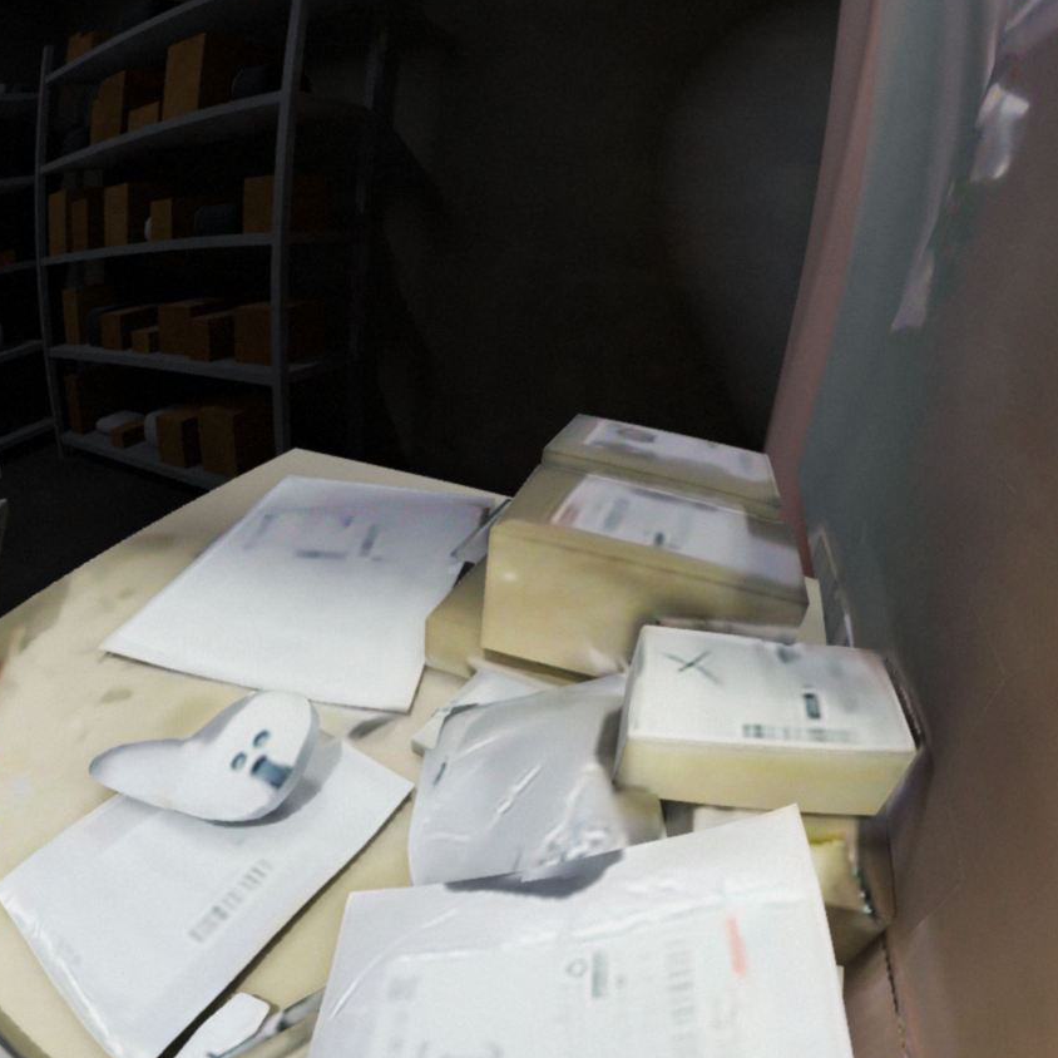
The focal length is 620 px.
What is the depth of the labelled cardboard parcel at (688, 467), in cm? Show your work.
True size ≈ 14.9 cm
Edges: (556, 435), (778, 489)
Size in pixels = √((778 − 556)² + (489 − 435)²) = 228 px
Depth = focal length × true size ÷ size in pixels = 620 × 14.9 ÷ 228 = 40.5 cm
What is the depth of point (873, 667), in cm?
26.9
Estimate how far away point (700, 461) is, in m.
0.395
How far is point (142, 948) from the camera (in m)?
0.185
